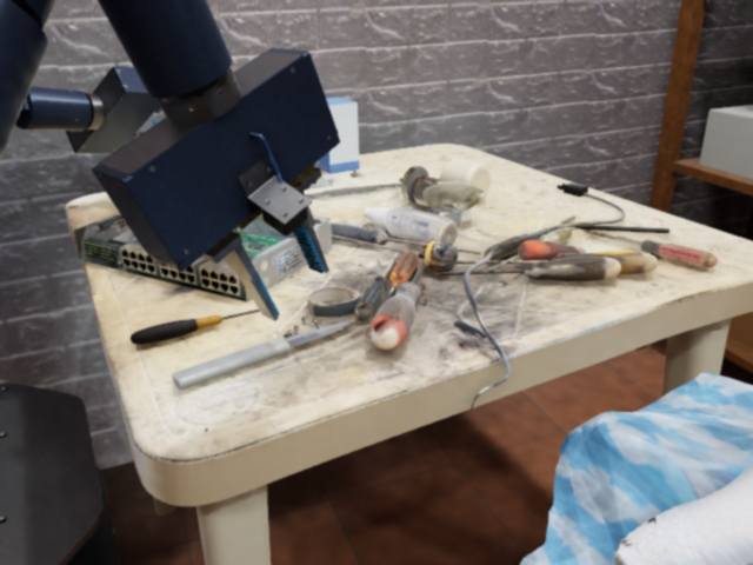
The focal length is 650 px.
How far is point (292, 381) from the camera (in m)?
0.578
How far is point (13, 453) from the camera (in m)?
0.937
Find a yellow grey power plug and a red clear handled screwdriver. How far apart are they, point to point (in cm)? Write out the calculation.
Yellow grey power plug: at (442, 254), depth: about 77.5 cm
Red clear handled screwdriver: at (652, 247), depth: about 81.3 cm
Difference across the image: about 26.7 cm
Depth difference = 81.3 - 77.5 = 3.8 cm
Straight-line distance = sqrt(difference across the image^2 + depth difference^2) = sqrt(26.7^2 + 3.8^2) = 27.0 cm
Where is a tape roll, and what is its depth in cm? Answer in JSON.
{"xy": [351, 301], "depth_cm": 69.1}
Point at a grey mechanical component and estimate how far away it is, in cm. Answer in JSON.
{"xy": [466, 174], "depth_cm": 99.9}
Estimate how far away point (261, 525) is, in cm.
60.6
